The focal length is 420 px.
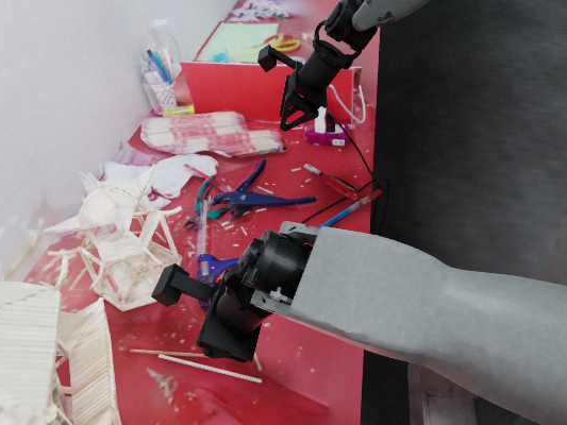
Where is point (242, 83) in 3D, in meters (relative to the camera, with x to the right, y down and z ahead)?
(-0.102, -0.316, 1.037)

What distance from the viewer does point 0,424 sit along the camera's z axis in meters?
0.340

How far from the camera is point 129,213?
594mm

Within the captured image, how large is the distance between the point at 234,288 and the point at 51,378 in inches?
7.33

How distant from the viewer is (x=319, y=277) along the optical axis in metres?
0.376

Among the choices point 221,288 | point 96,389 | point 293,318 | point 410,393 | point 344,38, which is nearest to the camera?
point 293,318

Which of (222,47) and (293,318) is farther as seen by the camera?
(222,47)

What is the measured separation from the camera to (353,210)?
818mm

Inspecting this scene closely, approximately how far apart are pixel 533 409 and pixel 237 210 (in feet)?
2.012

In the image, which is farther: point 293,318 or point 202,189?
point 202,189

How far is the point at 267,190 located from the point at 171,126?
0.327 metres

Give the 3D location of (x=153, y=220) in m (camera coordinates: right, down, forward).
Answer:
(-0.202, 0.012, 0.661)

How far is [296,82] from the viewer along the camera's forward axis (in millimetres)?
726

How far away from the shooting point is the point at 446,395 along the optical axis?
1053 mm

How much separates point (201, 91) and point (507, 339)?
37.36 inches

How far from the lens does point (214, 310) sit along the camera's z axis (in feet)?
1.675

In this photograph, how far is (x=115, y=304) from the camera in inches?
27.17
